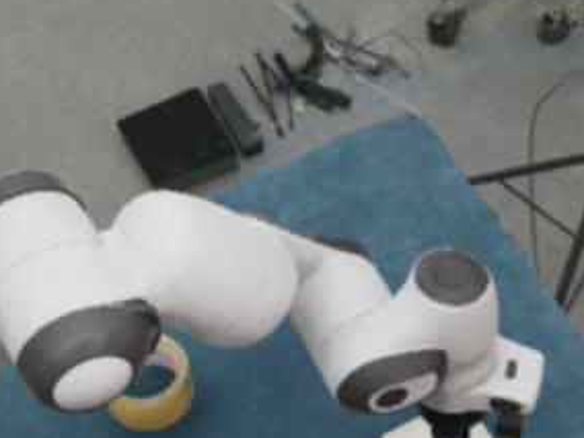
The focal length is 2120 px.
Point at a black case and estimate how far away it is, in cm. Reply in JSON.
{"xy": [194, 140], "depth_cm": 346.7}
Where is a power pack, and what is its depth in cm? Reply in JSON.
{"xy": [221, 97], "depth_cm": 352.2}
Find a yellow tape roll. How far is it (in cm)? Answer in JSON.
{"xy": [128, 412], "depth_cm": 233.3}
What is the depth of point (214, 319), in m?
1.768
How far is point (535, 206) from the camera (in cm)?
322.0
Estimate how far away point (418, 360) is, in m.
1.968
